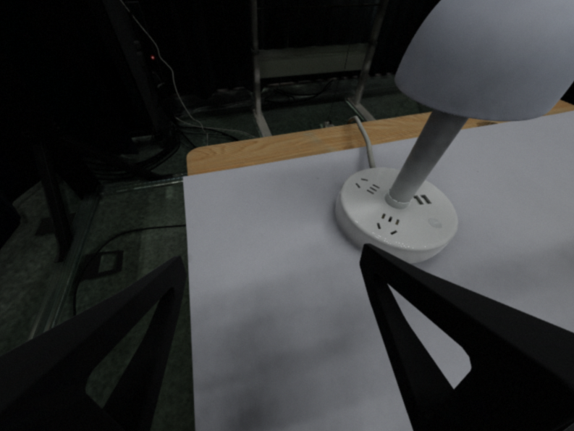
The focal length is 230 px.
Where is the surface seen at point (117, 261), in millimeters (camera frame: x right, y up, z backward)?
(-661, -175, -835)

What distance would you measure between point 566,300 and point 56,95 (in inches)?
55.21

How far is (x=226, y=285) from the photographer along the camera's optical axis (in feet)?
0.67

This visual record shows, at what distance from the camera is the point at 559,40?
109 mm

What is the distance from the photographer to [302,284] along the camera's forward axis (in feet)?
0.69

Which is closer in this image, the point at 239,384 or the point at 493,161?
the point at 239,384

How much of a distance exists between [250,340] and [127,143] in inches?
47.13

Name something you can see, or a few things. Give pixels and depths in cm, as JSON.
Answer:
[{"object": "white table lamp", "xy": [473, 71], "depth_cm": 12.1}]

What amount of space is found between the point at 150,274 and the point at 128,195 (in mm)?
1219

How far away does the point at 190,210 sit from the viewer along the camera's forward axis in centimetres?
25.8

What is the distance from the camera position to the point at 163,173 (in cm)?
116.9

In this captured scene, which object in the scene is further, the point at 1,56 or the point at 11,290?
the point at 11,290

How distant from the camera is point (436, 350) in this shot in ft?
0.61

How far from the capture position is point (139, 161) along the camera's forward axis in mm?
1219

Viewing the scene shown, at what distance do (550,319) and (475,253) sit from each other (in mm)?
68

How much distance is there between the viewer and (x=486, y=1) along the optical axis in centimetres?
11.3

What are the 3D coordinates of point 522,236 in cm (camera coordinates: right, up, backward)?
(24.6, -2.1, -26.5)
